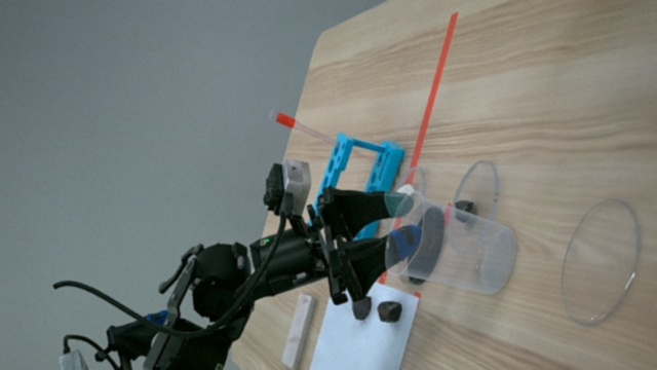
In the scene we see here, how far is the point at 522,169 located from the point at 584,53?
11.7cm

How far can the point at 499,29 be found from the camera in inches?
40.45

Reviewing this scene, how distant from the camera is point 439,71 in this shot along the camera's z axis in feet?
3.800

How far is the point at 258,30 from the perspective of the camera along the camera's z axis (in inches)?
84.09

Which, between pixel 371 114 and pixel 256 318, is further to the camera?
pixel 256 318

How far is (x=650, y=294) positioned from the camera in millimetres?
663

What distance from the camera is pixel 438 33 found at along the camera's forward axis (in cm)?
119.8

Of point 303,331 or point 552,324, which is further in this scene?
point 303,331

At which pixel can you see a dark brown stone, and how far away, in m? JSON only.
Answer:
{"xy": [385, 315], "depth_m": 1.058}

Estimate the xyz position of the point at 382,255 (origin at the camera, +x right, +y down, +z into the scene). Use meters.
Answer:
(0.050, 0.066, 0.932)

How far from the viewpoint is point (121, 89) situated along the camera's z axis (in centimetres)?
228.0

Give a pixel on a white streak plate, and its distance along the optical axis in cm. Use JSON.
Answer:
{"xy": [291, 360], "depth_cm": 136.8}

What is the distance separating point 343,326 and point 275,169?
356mm

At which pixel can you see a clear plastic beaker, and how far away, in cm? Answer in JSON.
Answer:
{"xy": [486, 256], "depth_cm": 84.5}

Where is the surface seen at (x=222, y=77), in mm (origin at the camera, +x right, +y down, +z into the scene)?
(-238, -241, 2242)

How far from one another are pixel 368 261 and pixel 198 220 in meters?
1.738

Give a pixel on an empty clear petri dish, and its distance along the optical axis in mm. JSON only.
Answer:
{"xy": [612, 231], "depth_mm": 718}

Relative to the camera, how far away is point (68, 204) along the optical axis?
259.2cm

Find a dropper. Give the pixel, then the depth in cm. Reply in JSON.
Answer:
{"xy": [279, 118], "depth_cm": 118.3}

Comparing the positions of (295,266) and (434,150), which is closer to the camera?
(295,266)

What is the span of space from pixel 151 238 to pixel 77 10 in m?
0.778

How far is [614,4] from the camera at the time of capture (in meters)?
0.816
